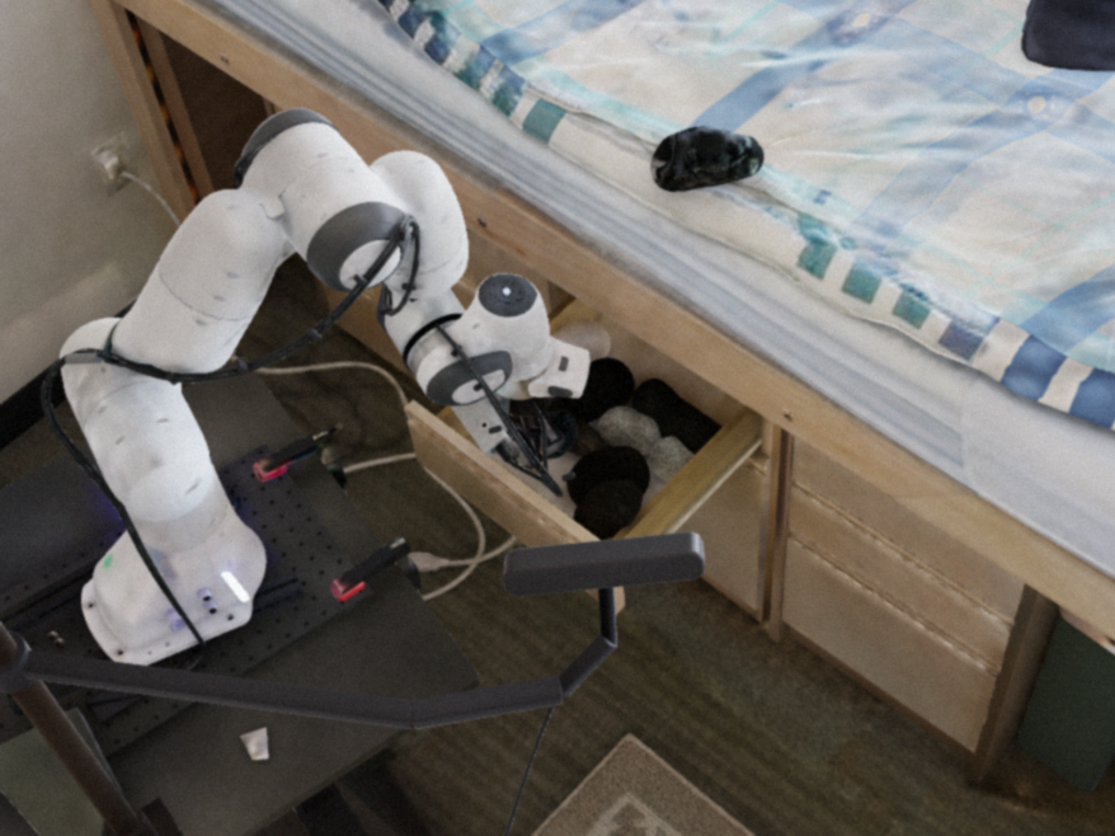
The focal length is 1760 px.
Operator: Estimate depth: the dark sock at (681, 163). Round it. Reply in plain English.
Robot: I'd say 2.0 meters.
